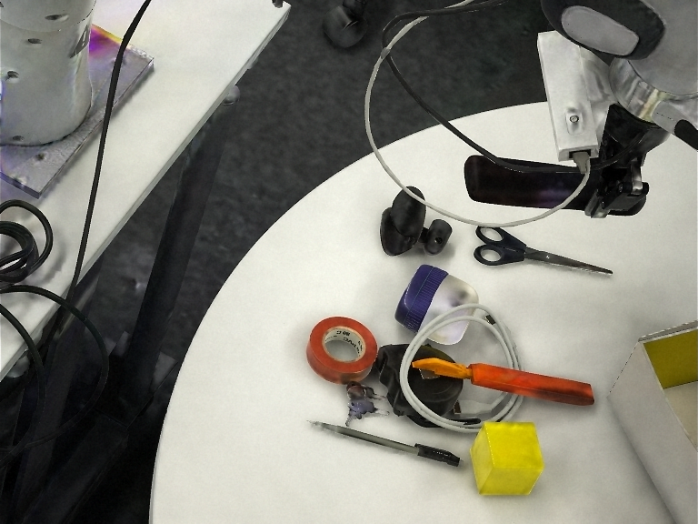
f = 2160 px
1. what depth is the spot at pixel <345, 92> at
Roughly 3.26 metres.
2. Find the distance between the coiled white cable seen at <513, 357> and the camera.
Maybe 2.09 metres.
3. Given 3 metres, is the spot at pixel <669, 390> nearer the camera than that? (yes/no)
yes
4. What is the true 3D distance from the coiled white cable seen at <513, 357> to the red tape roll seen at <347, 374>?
roughly 0.17 metres
